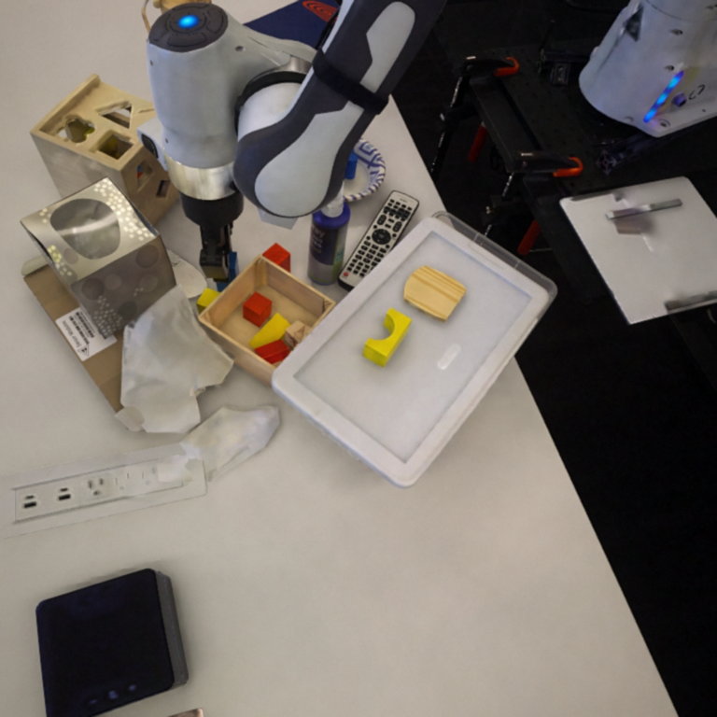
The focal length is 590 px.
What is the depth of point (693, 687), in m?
1.373
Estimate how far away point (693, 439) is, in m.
1.677
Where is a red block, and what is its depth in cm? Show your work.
Position in the image: (260, 311)
Endpoints: (249, 321), (264, 297)
Size in the image = √((264 - 249)² + (321 - 297)²) = 28 px
True size ≈ 4.1 cm
Distance = focal length · true size / size in the image = 590 · 4.1 / 28 = 86.4 cm
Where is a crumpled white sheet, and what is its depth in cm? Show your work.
Position in the image: (255, 425)
Endpoints: (160, 481), (274, 407)
Size in the image = √((274 - 160)² + (481 - 407)²) = 136 px
True size ≈ 16.6 cm
Distance = focal length · true size / size in the image = 590 · 16.6 / 136 = 72.0 cm
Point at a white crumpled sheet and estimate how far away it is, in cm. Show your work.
Position in the image: (161, 381)
Endpoints: (123, 406), (209, 336)
Size in the image = √((209 - 123)² + (406 - 336)²) = 111 px
True size ≈ 13.6 cm
Distance = focal length · true size / size in the image = 590 · 13.6 / 111 = 72.3 cm
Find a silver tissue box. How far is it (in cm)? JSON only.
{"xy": [86, 234], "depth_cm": 66.0}
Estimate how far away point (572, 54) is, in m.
0.905
